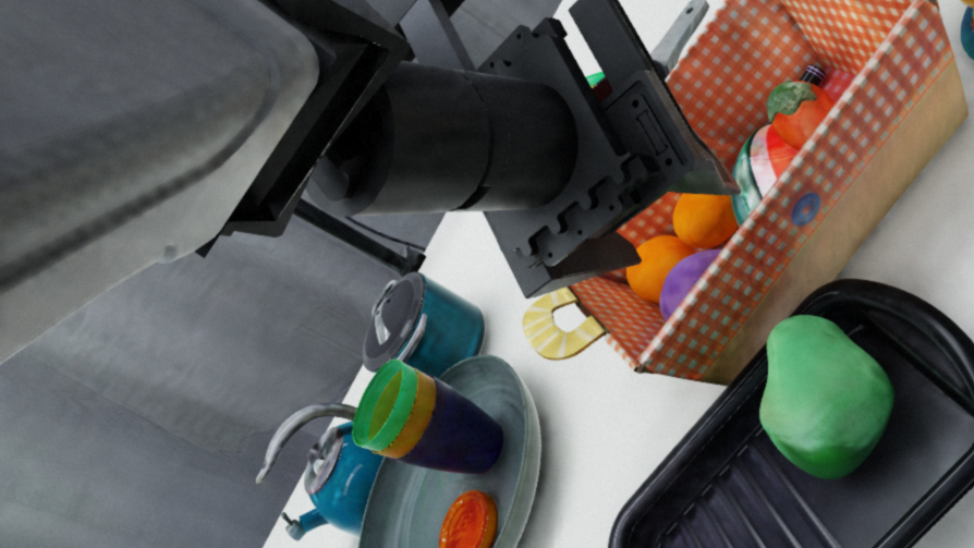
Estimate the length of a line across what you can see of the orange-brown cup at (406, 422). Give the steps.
Physical span ~ 7.2 cm
Opposite edges: (389, 457), (429, 377)
Span in pixels = sqrt((429 - 389)**2 + (457 - 377)**2) = 89 px
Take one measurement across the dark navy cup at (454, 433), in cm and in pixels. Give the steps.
Physical span ~ 6.4 cm
Opposite edges: (438, 470), (470, 399)
Span in pixels = sqrt((470 - 438)**2 + (470 - 399)**2) = 78 px
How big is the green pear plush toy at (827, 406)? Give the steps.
Physical span ~ 7.2 cm
Opposite edges: (767, 351), (873, 447)
Span in pixels = sqrt((873 - 767)**2 + (447 - 351)**2) = 143 px
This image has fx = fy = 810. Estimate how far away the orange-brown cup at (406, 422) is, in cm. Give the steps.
Distance from the camera = focal length * physical span / span in pixels = 810 * 7.2 / 89 = 65.5 cm
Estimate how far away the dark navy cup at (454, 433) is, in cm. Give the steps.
Distance from the camera = focal length * physical span / span in pixels = 810 * 6.4 / 78 = 66.5 cm
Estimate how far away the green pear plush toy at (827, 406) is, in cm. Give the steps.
Distance from the camera = focal length * physical span / span in pixels = 810 * 7.2 / 143 = 40.8 cm
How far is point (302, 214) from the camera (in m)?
1.010
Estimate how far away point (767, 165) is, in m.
0.547
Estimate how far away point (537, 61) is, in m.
0.355
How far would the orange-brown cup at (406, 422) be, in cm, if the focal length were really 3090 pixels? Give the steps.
Distance from the camera = focal length * physical span / span in pixels = 3090 * 7.2 / 89 = 250.0 cm
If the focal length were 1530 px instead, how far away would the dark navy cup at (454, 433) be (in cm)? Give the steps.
Distance from the camera = focal length * physical span / span in pixels = 1530 * 6.4 / 78 = 125.5 cm
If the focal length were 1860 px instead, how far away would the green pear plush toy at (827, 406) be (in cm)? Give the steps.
Distance from the camera = focal length * physical span / span in pixels = 1860 * 7.2 / 143 = 93.7 cm
